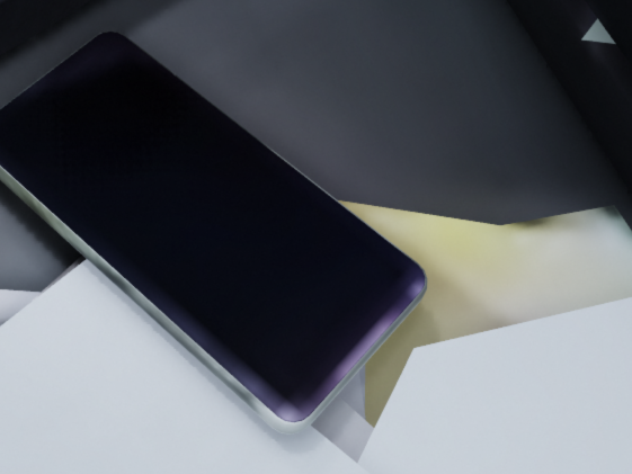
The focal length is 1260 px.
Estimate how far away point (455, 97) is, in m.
0.52
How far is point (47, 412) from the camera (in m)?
0.43
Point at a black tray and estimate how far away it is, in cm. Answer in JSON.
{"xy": [569, 23], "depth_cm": 49.4}
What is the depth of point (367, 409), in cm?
45.8
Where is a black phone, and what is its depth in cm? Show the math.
Position in the image: (309, 307)
Endpoints: (46, 73), (364, 363)
Size in the image = sqrt((364 - 46)^2 + (363 - 73)^2) = 430 px
True size ≈ 16.3 cm
Distance from the camera = focal length * true size / size in the image = 1260 * 16.3 / 430 = 47.8 cm
